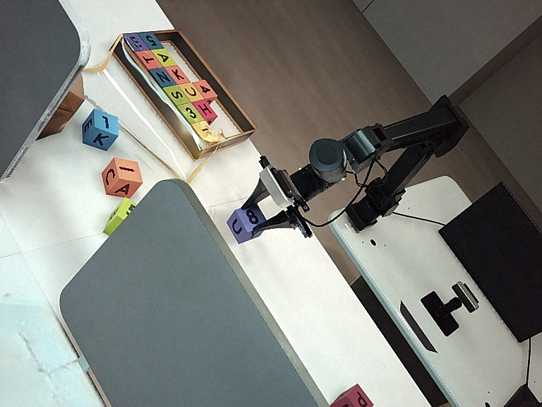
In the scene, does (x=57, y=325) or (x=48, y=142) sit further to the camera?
(x=48, y=142)

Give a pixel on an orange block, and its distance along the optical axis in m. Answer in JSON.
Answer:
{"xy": [205, 90], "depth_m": 1.561}

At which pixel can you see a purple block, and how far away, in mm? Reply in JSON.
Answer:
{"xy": [238, 228], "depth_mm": 1272}

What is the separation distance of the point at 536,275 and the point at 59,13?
1396 millimetres

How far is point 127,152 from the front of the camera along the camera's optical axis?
135.1 centimetres

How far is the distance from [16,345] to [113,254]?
19.8 centimetres

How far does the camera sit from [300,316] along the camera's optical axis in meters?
1.39

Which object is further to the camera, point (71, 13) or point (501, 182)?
point (501, 182)

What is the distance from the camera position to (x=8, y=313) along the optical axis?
98.6 cm

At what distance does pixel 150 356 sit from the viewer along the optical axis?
0.91 meters

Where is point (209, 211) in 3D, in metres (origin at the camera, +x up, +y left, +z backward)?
(-0.016, 0.125, -1.403)

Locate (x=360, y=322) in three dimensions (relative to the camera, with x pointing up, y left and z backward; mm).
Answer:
(-258, -194, -1503)

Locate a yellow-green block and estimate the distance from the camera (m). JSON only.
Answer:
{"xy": [163, 58], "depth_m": 1.532}

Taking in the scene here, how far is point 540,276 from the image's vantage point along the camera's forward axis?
1806mm

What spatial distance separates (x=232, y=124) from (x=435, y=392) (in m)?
0.85

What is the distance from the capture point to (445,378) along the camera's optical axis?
62.86 inches

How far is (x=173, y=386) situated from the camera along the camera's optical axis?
89.7 cm

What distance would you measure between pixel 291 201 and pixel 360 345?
1.451ft

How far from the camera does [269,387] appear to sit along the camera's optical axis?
0.80 meters
